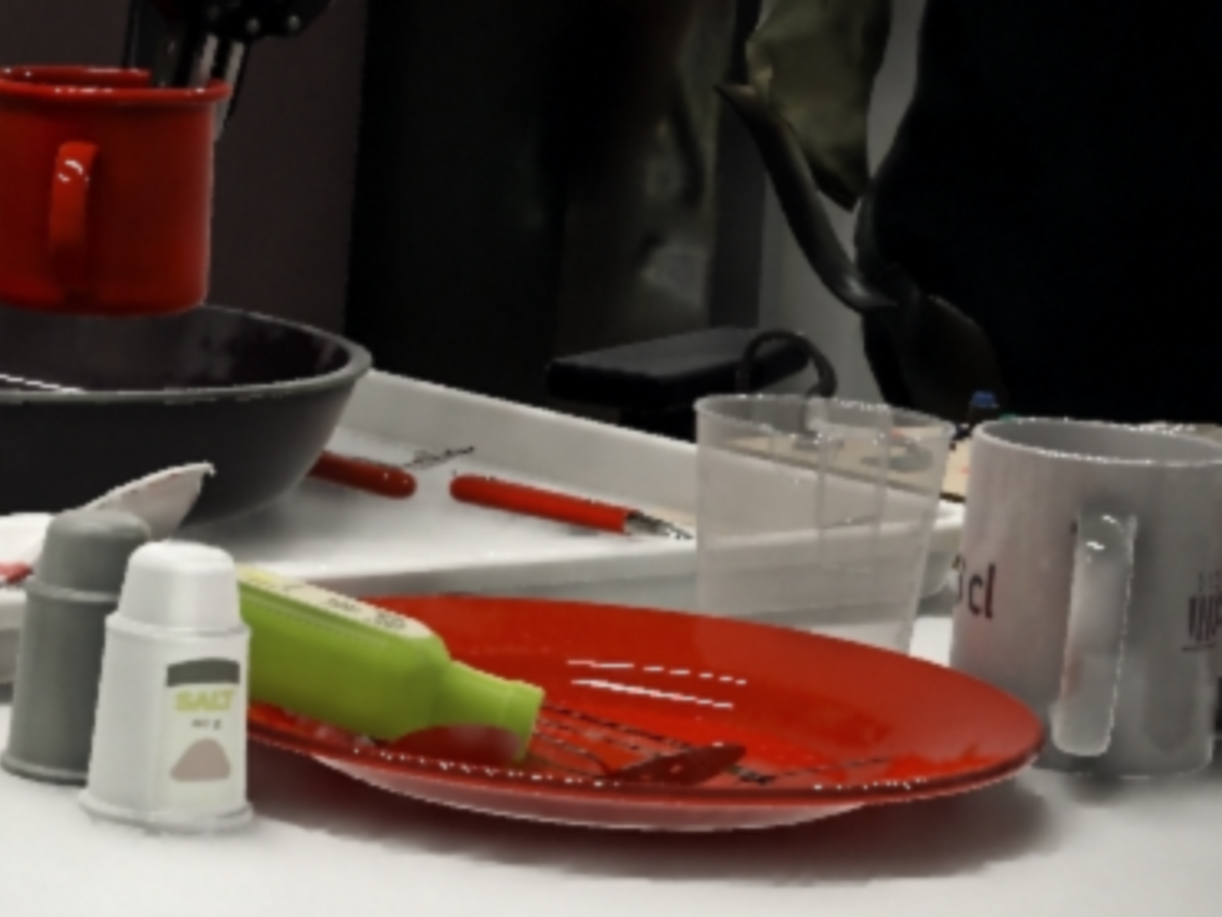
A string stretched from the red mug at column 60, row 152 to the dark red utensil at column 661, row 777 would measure 1.5 ft.
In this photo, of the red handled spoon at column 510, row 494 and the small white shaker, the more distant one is the red handled spoon.
